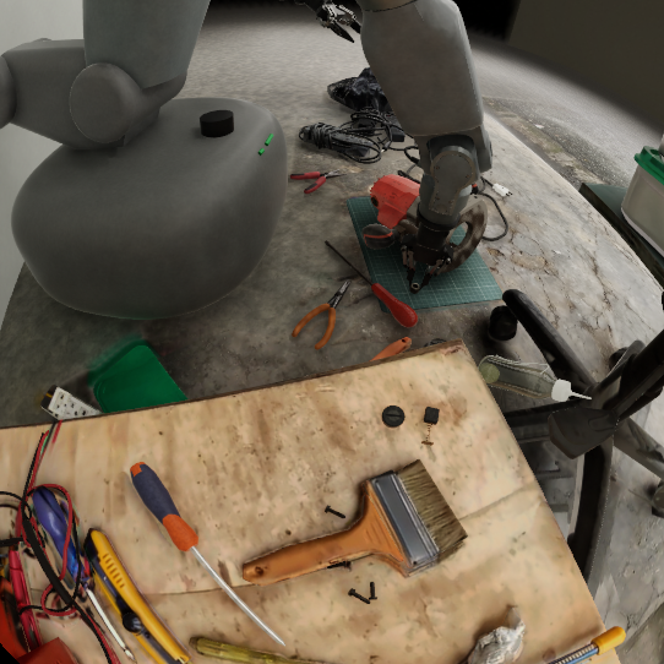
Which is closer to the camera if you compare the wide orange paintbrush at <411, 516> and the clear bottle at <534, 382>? the wide orange paintbrush
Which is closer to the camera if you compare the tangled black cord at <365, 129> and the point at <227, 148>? the point at <227, 148>
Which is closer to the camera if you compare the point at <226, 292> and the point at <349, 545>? the point at <349, 545>
